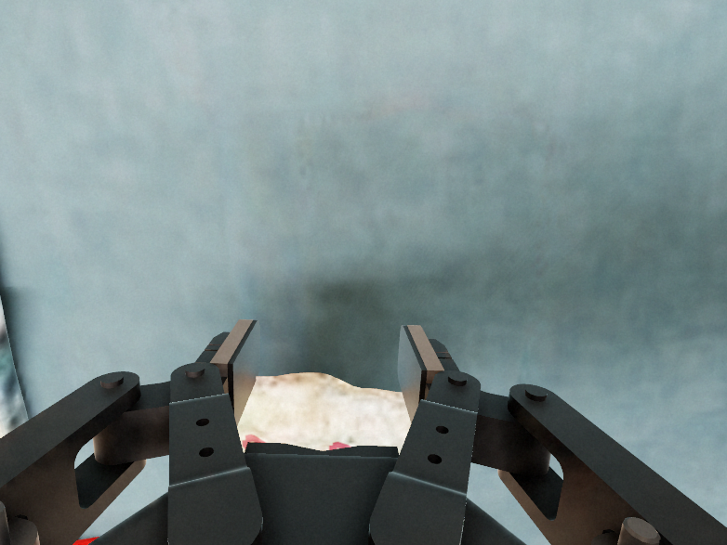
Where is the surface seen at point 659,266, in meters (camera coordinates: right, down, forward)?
(0.136, -0.003, 0.198)

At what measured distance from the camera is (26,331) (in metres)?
0.196

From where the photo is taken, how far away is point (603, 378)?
0.214m

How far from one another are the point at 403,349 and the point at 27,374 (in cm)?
19.4

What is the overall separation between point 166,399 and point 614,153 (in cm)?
19.5

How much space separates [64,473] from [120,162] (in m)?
0.138

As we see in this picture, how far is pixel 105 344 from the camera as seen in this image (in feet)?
0.654

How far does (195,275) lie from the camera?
191 mm

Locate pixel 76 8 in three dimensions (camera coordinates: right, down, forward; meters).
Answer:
(-0.115, -0.106, 0.157)

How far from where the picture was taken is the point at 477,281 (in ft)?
0.646

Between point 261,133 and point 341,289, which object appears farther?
point 341,289

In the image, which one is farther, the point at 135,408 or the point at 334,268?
the point at 334,268

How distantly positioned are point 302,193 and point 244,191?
0.026 metres

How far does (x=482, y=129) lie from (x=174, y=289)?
0.515ft

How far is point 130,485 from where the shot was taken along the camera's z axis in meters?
0.224

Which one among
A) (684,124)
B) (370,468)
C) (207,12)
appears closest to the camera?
(370,468)

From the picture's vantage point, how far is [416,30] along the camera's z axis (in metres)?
0.165

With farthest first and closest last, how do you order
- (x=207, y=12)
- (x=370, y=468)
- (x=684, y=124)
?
1. (x=684, y=124)
2. (x=207, y=12)
3. (x=370, y=468)

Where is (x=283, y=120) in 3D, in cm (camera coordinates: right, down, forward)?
(-3.5, -6.5, 17.2)

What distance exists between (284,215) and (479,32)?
11.0 cm

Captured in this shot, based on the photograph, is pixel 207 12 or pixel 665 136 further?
pixel 665 136

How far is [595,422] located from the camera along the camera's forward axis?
22.2 cm

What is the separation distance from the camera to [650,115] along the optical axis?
0.178 metres
